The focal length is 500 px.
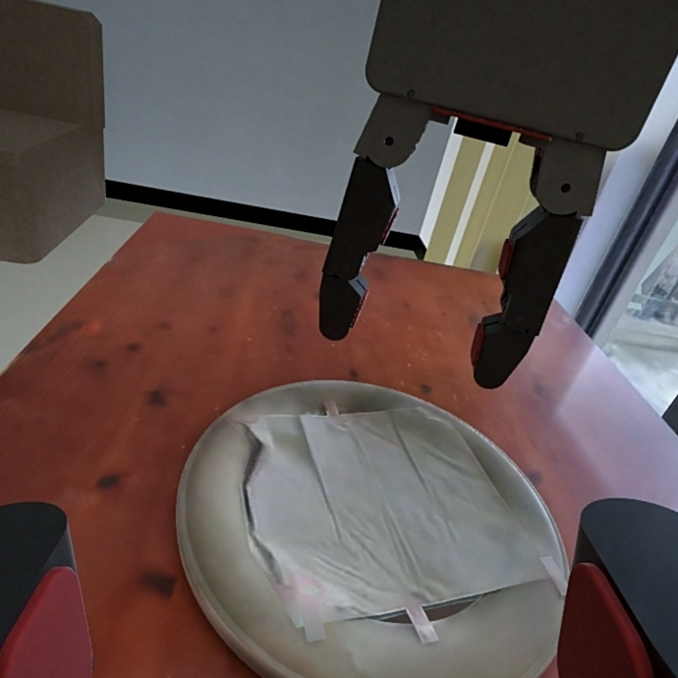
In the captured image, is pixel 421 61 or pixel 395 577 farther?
pixel 421 61

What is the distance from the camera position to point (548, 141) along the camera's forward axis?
32.2cm

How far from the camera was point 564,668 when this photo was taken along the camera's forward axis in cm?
10.3

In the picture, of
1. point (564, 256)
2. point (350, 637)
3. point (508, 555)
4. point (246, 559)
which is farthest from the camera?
point (564, 256)

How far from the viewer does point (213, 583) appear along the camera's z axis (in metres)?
0.239

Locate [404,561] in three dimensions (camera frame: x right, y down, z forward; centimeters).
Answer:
(3.6, 12.3, 27.4)

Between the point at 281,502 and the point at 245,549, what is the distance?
4.0 cm

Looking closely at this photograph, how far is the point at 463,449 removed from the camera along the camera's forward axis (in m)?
0.362

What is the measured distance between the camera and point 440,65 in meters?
0.315

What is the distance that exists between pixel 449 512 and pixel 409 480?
3.2 cm

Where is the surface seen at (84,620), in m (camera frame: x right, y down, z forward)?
(-0.053, 0.058, 0.101)

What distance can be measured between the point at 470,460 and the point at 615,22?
0.929 feet

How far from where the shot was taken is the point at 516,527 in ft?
1.013

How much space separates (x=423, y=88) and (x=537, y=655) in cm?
32.9

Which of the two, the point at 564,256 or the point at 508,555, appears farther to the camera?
the point at 564,256

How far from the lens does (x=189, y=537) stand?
259 mm

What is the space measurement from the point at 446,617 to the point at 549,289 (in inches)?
8.98

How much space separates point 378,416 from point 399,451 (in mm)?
36

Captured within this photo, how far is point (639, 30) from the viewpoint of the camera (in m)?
0.289

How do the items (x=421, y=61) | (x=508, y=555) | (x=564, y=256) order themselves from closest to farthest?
(x=508, y=555) → (x=421, y=61) → (x=564, y=256)

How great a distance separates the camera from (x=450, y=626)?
246 mm

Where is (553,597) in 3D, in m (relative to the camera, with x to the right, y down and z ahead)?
(0.117, 0.141, 0.273)
